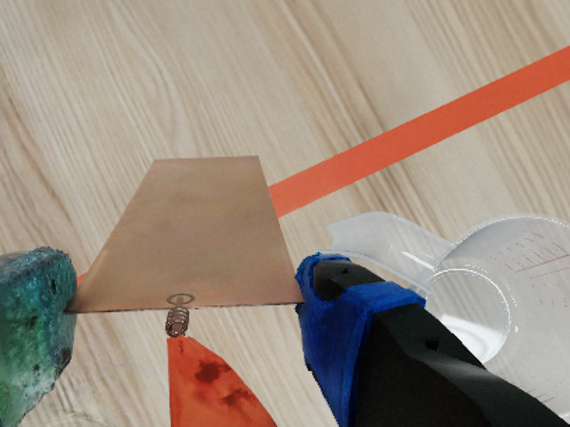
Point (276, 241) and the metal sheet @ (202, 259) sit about 2.1 cm from each other.
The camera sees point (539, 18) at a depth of 39.3 cm.
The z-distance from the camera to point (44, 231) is 34.6 cm.
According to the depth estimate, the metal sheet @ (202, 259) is 12.9 cm from the camera.
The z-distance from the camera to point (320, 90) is 37.5 cm.
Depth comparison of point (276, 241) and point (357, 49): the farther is point (357, 49).
